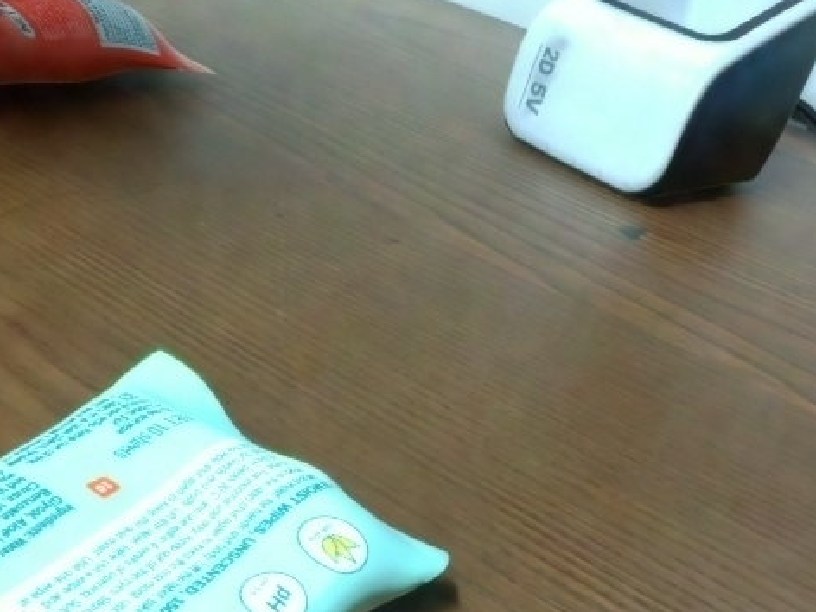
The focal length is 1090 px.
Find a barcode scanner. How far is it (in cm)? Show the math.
Location: (711, 26)
Edges: (548, 4), (793, 109)
Span in the image = √((793 − 548)² + (109 − 4)²) = 267 px
Real span ≈ 11.6 cm
Distance = focal length × real span ÷ span in the image = 1090 × 11.6 ÷ 267 = 47.4 cm
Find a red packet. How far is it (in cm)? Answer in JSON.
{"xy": [66, 45], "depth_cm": 39.6}
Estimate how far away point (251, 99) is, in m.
0.457
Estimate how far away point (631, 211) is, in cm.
44.0
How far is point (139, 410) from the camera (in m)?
0.210
